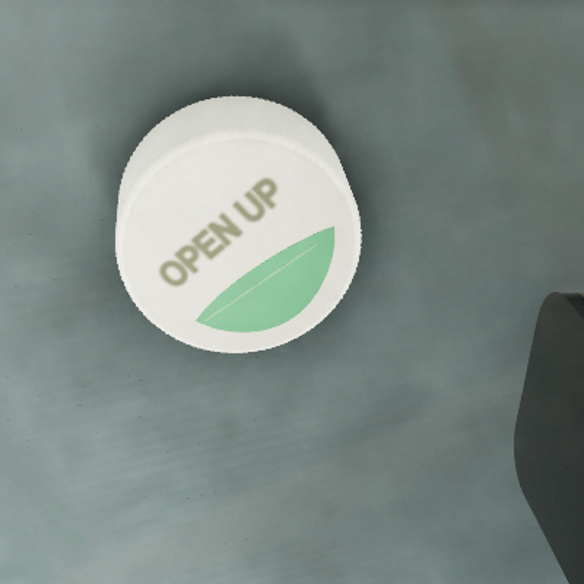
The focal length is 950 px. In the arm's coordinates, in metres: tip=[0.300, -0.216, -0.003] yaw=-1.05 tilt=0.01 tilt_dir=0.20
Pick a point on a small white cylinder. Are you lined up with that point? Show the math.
Small white cylinder: at (197, 228)
Spot straight below the gripper: (219, 256)
Gap right in the picture ~ -0.003 m
Gap up in the picture ~ 0.004 m
Picture right, in the arm's axes = (cos(yaw), sin(yaw)) = (cos(-1.05), sin(-1.05)) = (0.498, -0.867)
Picture up, in the arm's axes = (-sin(yaw), cos(yaw)) = (0.867, 0.498)
Move = gap right * picture right + gap up * picture up = -0.003 * (0.498, -0.867) + 0.004 * (0.867, 0.498) = (0.002, 0.005) m
Target = tip + move = (0.300, -0.216) + (0.002, 0.005) = (0.302, -0.211) m
Length of the move = sqrt(0.002**2 + 0.005**2) = 0.005 m
Lined up (within 0.02 m)? 0.005 < 0.02, so yes
